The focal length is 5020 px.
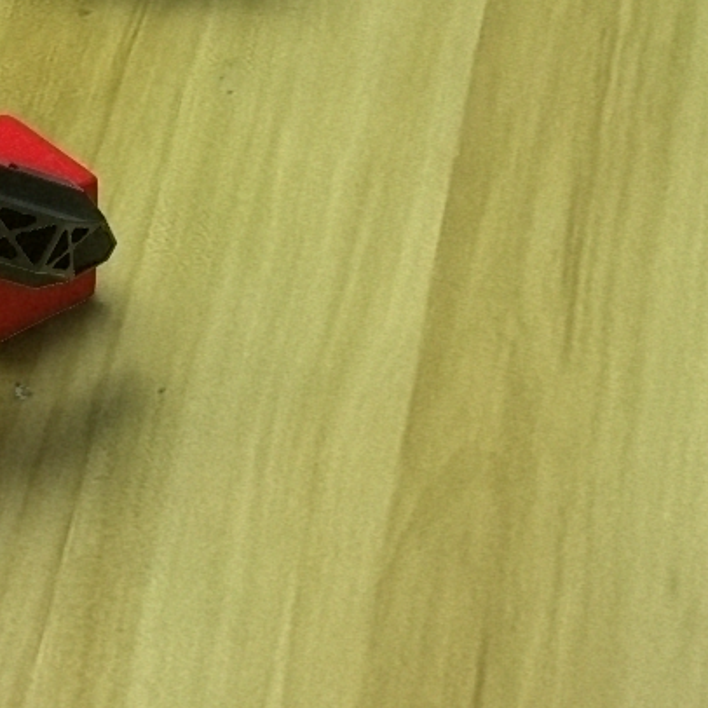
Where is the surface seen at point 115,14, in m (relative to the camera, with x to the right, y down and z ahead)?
(-0.070, -0.100, 1.477)

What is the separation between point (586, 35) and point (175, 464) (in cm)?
24.1

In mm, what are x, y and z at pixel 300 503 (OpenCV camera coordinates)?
(-14, 39, 1298)

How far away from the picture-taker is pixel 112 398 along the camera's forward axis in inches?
52.35

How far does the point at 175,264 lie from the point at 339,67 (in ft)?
0.362

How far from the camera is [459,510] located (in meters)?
1.299

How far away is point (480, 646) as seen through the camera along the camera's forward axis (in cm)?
125.6

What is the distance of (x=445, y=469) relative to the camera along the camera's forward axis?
131.2cm

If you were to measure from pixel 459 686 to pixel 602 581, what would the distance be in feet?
0.186

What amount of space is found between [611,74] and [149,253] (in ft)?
0.539

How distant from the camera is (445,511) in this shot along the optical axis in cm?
129.8

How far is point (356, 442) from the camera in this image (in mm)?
1320

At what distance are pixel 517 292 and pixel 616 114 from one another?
0.094 meters

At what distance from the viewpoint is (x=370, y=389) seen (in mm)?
1338

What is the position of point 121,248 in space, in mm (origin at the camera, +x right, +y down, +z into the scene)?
(-64, -29, 1384)

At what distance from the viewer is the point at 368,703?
1236mm

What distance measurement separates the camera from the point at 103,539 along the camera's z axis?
128.2cm
